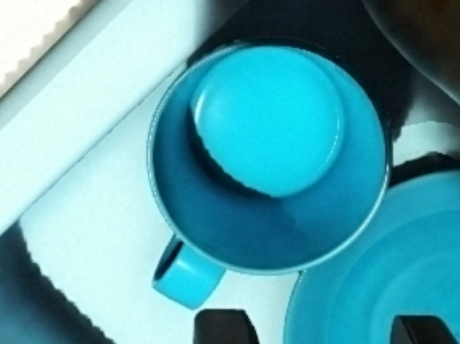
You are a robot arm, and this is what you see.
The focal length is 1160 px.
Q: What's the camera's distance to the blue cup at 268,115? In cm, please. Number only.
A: 31
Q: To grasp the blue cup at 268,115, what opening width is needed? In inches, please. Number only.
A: 2
